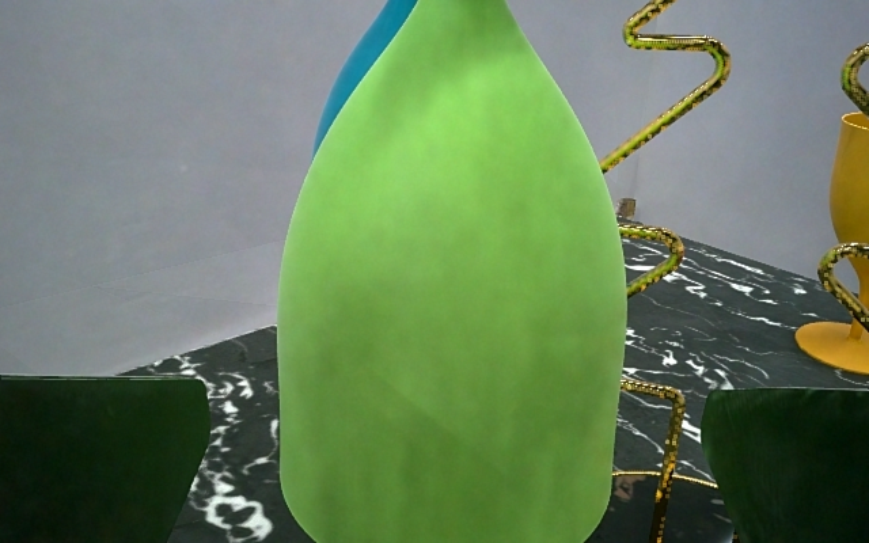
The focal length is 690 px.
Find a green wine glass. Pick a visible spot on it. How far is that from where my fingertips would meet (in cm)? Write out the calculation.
Where the fingertips would meet: pixel (454, 370), depth: about 11.7 cm
Green wine glass: pixel (484, 242), depth: about 12.0 cm
Ahead = object depth - fingertip depth = 12.0 - 11.7 = 0.3 cm
Right of the fingertips: about 0.5 cm
Down from the fingertips: about -2.2 cm
Total distance = sqrt(ahead^2 + right^2 + down^2) = sqrt(0.3^2 + 0.5^2 + (-2.2)^2) = 2.3 cm
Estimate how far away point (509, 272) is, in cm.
12.1
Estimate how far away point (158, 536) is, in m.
0.104
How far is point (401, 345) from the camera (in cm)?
12.3
